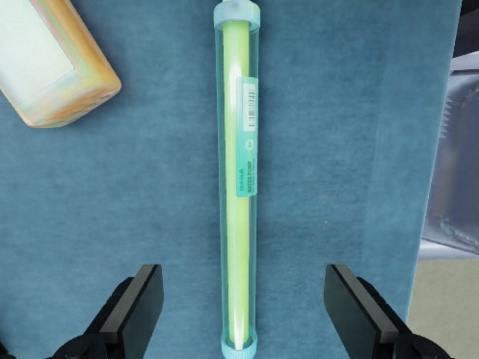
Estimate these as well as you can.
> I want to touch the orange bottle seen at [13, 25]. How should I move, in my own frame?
Left: 13 centimeters / up: 12 centimeters / forward: 6 centimeters.
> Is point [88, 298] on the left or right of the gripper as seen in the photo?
Left.
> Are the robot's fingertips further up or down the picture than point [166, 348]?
Up.
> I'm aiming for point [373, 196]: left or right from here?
Right.
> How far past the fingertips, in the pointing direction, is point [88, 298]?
Approx. 10 centimeters.
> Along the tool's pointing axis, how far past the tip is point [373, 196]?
Approx. 10 centimeters.
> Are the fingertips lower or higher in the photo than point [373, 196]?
Lower.
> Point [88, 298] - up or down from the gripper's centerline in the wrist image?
Down.
